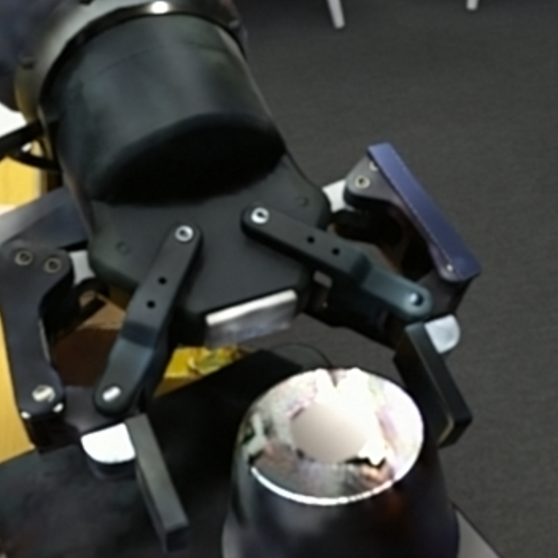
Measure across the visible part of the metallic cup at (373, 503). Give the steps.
True span ≈ 6.9 cm
Edge pixels: (230, 503), (452, 503)
Apparent span = 452 - 230 = 222 px
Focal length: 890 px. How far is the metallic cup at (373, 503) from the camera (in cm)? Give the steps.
Depth = focal length * true span / apparent span = 890 * 6.9 / 222 = 27.7 cm
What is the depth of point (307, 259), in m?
0.29
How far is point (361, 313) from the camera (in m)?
0.30
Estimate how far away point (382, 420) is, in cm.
26.7
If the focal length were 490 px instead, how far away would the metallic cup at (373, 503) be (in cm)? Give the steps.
Depth = focal length * true span / apparent span = 490 * 6.9 / 222 = 15.2 cm
